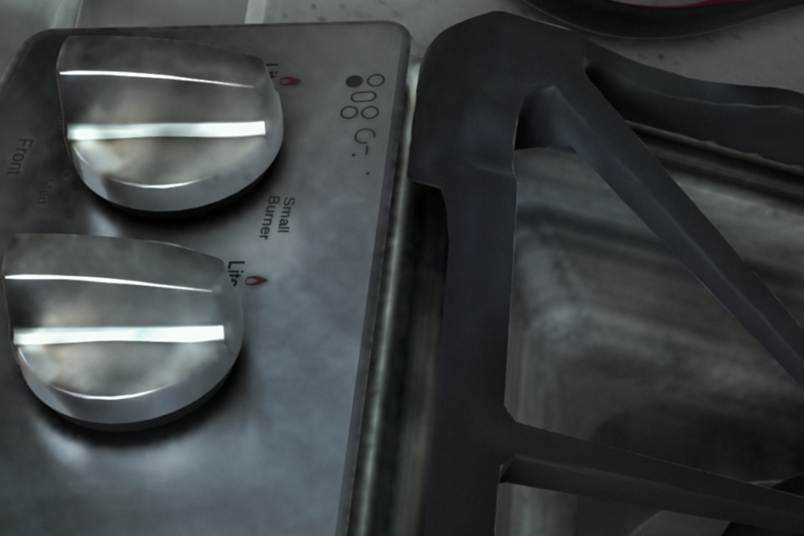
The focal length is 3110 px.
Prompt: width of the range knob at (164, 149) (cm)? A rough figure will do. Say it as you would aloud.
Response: six centimetres

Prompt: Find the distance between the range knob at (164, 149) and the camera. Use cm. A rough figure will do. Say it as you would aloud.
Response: seventy-seven centimetres

